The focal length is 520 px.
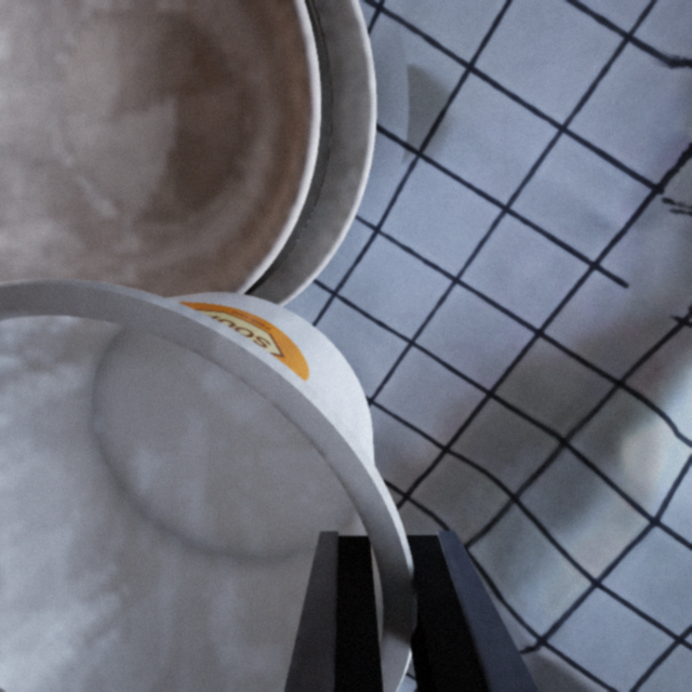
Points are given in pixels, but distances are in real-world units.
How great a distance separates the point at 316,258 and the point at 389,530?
0.452 ft

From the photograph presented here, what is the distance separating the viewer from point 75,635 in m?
0.170

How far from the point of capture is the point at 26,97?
224 mm

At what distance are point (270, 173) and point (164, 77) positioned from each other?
6.1cm

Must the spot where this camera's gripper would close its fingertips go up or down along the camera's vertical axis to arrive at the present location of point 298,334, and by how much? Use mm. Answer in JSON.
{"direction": "up", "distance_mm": 59}

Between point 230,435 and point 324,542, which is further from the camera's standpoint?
point 230,435

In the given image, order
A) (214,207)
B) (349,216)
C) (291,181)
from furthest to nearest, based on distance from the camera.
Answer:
(214,207) > (349,216) > (291,181)

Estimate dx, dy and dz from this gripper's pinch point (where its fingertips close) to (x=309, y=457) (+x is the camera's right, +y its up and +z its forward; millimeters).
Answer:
(-23, 15, 63)

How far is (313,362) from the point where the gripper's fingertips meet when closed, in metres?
0.058

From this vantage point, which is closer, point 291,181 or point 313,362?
point 313,362

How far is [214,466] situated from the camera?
0.198 m

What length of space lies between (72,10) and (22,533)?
0.663ft

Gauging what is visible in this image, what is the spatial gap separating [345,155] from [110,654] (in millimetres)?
198

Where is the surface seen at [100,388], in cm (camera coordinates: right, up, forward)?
(-9.1, -1.6, 19.3)

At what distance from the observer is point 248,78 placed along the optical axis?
0.694ft

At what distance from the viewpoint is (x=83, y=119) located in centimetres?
22.9

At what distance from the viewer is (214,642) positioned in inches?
6.99

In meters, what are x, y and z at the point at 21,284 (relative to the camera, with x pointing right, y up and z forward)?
(-0.065, 0.012, 0.104)

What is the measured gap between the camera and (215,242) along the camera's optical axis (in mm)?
227

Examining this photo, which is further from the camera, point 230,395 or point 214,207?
point 214,207

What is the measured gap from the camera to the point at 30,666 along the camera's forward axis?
0.520 feet

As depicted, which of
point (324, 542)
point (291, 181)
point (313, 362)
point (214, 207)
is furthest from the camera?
point (214, 207)

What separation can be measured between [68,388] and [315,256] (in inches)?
4.18

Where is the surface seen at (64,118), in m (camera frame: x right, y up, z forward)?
(-0.124, 0.100, 0.229)

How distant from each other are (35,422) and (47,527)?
1.47 inches

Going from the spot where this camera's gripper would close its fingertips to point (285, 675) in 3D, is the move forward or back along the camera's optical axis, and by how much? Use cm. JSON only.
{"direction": "forward", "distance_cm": 3.3}

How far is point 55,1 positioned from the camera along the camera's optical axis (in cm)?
21.0
